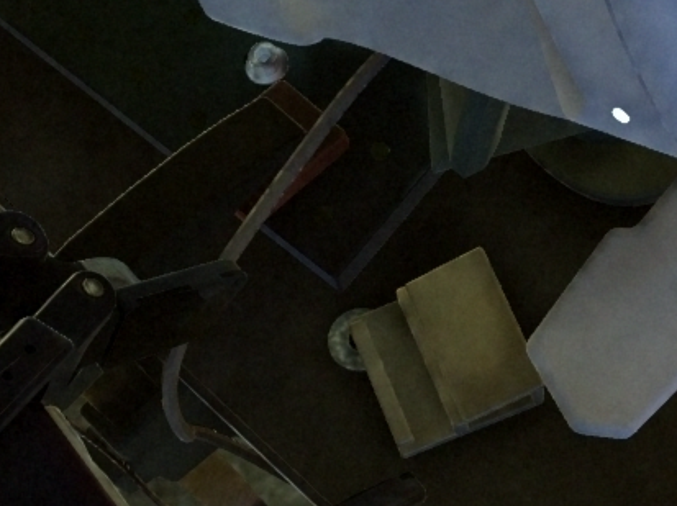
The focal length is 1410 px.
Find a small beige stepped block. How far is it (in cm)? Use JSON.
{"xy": [446, 375], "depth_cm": 38.2}
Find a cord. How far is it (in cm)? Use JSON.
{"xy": [333, 112], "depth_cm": 38.5}
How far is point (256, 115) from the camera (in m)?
0.407
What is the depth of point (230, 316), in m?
0.419
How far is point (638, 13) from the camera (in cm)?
19.0
